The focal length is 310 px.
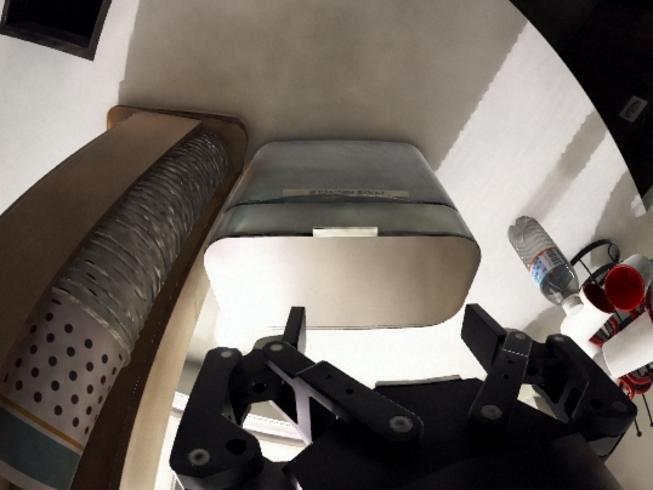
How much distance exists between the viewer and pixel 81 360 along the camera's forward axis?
12.6 cm

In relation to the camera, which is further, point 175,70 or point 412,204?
point 175,70

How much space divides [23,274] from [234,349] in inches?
6.13

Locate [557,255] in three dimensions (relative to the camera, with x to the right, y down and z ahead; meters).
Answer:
(0.347, 0.013, 0.369)

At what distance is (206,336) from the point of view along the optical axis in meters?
0.690

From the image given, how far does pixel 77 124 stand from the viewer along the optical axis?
359mm

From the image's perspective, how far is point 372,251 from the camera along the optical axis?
0.233 m

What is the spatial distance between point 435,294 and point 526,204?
1.080ft

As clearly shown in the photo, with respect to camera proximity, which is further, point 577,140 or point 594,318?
point 594,318

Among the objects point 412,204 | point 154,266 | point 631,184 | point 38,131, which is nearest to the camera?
point 154,266

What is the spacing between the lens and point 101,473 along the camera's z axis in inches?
5.15

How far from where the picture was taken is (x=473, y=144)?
392 millimetres

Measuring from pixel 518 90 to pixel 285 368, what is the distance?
1.477ft

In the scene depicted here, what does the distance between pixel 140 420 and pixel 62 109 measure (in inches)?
19.58

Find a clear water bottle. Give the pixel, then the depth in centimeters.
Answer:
(538, 243), 40.2 centimeters

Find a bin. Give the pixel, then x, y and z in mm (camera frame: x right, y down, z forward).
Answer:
[367,216], at (32, -23, 243)

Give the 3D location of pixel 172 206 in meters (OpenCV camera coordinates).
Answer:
(-0.138, -0.035, 0.250)

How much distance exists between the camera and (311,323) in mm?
289

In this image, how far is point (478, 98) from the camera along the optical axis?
34.8 cm
